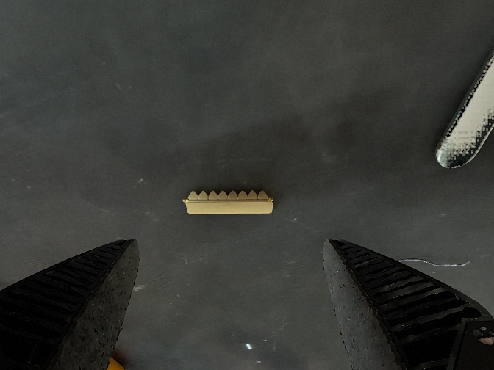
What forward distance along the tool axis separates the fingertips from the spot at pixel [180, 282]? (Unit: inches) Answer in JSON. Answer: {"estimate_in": 1.7}
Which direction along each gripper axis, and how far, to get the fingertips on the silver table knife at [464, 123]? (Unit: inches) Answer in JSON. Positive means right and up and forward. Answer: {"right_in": 3.0, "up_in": 1.6, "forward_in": 0.3}
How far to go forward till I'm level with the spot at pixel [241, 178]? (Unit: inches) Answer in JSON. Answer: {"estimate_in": 0.7}
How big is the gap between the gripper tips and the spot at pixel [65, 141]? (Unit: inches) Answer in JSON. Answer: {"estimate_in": 2.6}
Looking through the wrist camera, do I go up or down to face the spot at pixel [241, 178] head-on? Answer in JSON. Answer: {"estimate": "up"}
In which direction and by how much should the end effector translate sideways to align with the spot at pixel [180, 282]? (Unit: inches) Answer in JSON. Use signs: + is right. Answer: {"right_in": -1.0}
